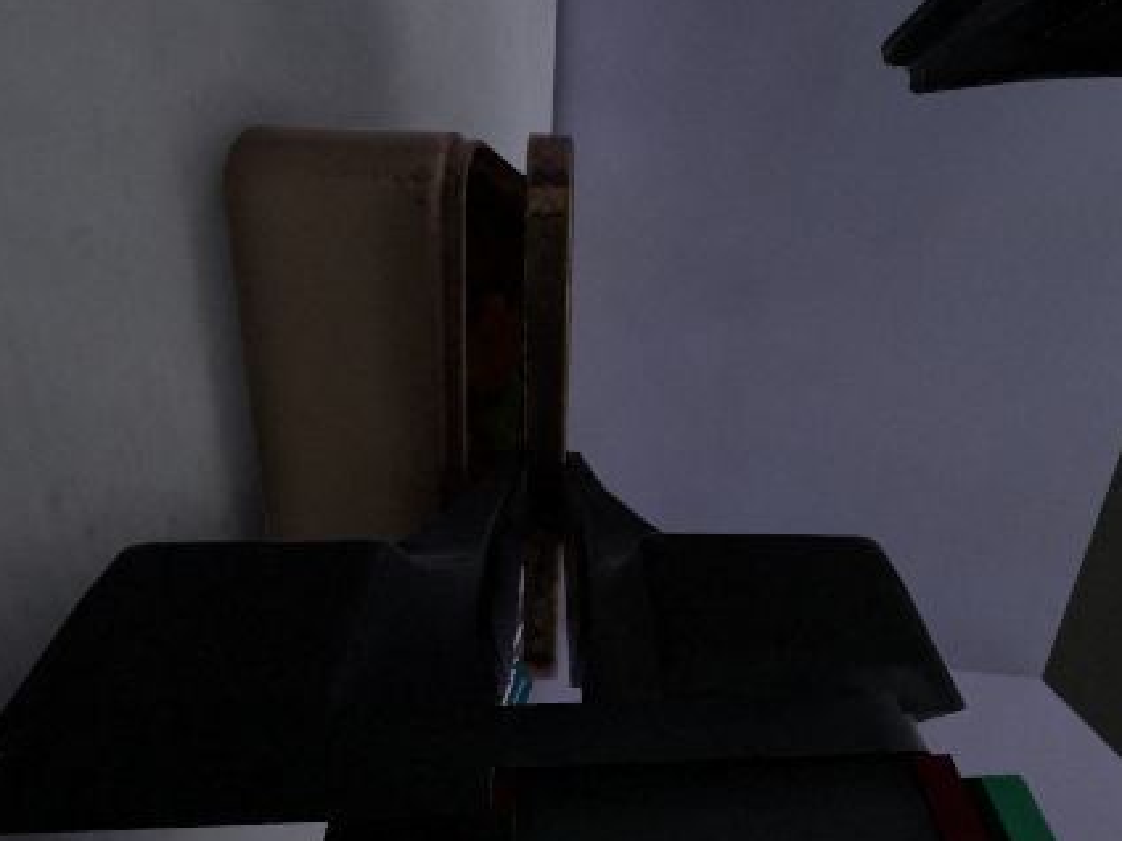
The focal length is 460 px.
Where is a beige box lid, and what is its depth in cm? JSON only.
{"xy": [549, 302], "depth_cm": 12.0}
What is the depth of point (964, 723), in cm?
73.7
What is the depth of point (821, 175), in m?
0.67
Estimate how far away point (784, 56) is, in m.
0.64
